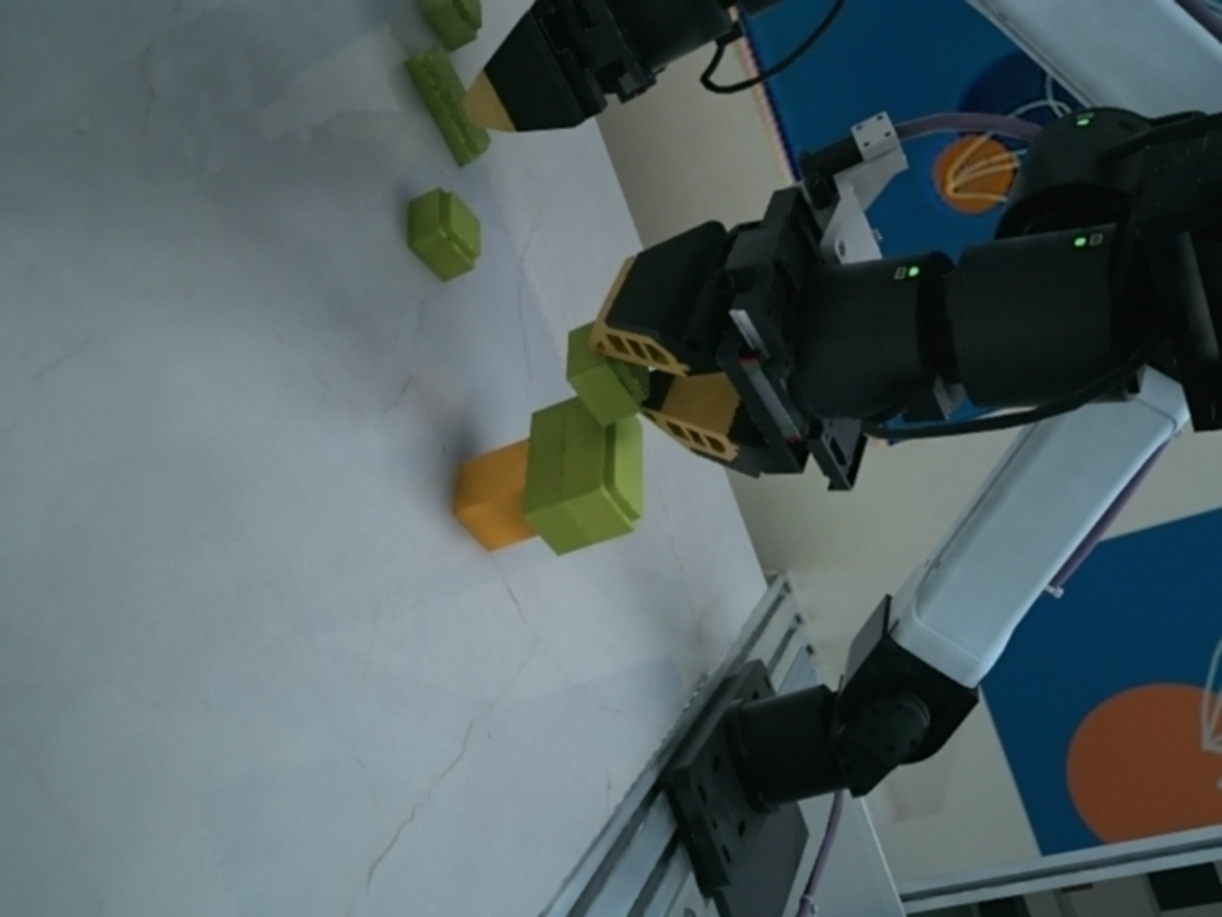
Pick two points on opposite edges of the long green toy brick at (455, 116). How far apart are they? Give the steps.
Real size ≈ 6.3 cm
Edge pixels: (421, 52), (477, 157)
Size in the image = √((477 − 421)² + (157 − 52)²) = 119 px
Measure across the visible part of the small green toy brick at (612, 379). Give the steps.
Real size ≈ 4.5 cm
Edge pixels: (574, 329), (637, 413)
Size in the image = √((637 − 574)² + (413 − 329)²) = 105 px
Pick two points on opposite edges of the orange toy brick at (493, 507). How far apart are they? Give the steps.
Real size ≈ 4.5 cm
Edge pixels: (488, 452), (497, 548)
Size in the image = √((497 − 488)² + (548 − 452)²) = 96 px
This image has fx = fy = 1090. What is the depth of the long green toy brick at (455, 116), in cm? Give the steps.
Depth = focal length × real size / size in the image = 1090 × 6.3 / 119 = 57.7 cm
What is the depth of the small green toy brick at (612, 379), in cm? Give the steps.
Depth = focal length × real size / size in the image = 1090 × 4.5 / 105 = 46.7 cm
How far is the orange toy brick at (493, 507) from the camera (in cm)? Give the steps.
Depth = focal length × real size / size in the image = 1090 × 4.5 / 96 = 51.1 cm
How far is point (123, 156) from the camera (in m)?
0.371
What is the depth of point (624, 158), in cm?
96.7
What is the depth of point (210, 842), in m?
0.311
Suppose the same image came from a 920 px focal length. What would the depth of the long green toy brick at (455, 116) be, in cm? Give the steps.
Depth = focal length × real size / size in the image = 920 × 6.3 / 119 = 48.7 cm
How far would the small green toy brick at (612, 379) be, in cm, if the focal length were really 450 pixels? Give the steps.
Depth = focal length × real size / size in the image = 450 × 4.5 / 105 = 19.3 cm
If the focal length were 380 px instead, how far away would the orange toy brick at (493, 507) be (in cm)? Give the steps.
Depth = focal length × real size / size in the image = 380 × 4.5 / 96 = 17.8 cm
